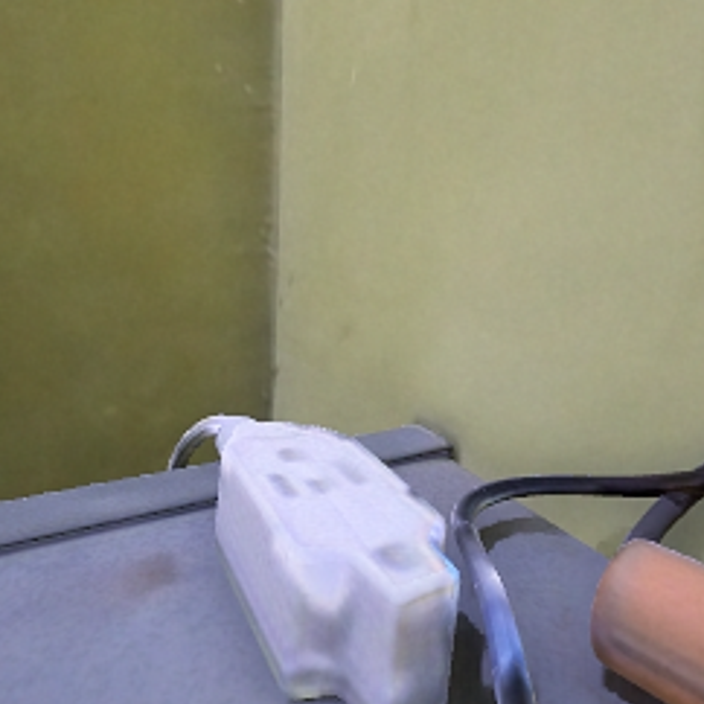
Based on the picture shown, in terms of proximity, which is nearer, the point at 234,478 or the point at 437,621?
the point at 437,621

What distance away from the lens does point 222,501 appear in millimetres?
86

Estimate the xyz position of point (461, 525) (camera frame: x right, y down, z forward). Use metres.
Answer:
(0.017, 0.032, 0.090)

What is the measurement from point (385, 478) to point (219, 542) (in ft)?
0.113

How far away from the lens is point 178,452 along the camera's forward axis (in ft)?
0.421

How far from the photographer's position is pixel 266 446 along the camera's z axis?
93 mm

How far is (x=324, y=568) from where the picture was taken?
61mm

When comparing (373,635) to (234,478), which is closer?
(373,635)

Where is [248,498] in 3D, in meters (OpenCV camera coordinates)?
(-0.018, 0.024, 0.074)

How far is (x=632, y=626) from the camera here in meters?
0.068

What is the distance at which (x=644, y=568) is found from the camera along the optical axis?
0.071m

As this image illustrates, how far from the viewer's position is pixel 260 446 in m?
0.092

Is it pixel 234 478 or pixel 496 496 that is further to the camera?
pixel 496 496

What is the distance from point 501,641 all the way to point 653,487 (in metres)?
0.049

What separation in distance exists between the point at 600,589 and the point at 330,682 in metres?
0.039

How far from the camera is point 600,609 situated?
0.231 feet

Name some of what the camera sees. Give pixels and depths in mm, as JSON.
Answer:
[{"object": "white extension socket", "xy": [382, 589], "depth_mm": 57}]
